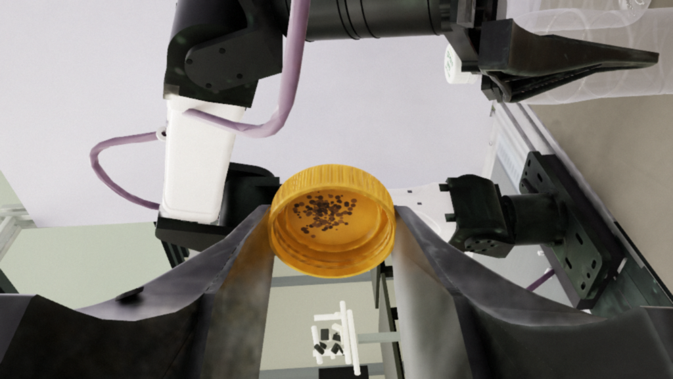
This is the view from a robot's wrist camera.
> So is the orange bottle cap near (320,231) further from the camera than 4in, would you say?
yes
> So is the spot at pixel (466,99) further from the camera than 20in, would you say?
yes
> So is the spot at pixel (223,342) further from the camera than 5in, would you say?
no
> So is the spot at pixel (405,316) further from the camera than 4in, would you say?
yes
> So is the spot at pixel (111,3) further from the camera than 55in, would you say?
no
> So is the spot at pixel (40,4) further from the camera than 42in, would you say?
no
